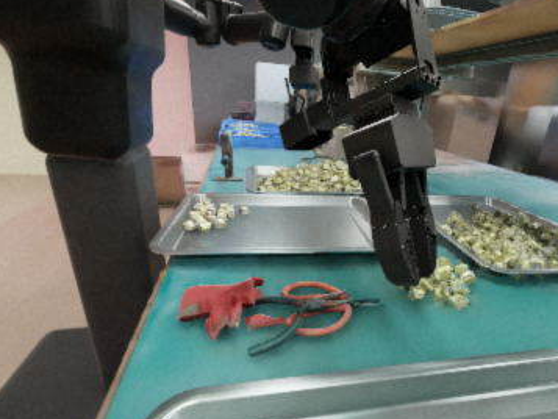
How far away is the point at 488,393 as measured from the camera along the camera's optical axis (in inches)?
9.12

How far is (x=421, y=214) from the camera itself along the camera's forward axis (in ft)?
1.016

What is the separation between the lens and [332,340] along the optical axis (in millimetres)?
302

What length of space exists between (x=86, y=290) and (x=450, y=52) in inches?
37.71

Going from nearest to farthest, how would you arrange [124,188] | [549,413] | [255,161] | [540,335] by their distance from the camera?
1. [549,413]
2. [540,335]
3. [124,188]
4. [255,161]

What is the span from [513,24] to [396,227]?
449 mm

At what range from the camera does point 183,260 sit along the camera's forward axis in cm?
46.3

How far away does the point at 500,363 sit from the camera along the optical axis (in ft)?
0.784

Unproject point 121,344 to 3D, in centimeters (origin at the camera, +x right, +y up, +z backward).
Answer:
(-33.3, -30.4, -73.9)

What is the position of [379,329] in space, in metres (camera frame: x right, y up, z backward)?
(0.108, -0.127, -0.315)

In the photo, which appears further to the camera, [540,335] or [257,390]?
[540,335]

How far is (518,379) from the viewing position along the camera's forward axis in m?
0.236

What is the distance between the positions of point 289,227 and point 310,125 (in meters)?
0.259

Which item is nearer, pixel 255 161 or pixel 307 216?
pixel 307 216

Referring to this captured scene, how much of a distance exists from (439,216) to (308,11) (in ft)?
1.783

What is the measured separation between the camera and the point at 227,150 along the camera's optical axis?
2.817 feet

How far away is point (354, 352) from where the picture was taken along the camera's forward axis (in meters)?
0.285
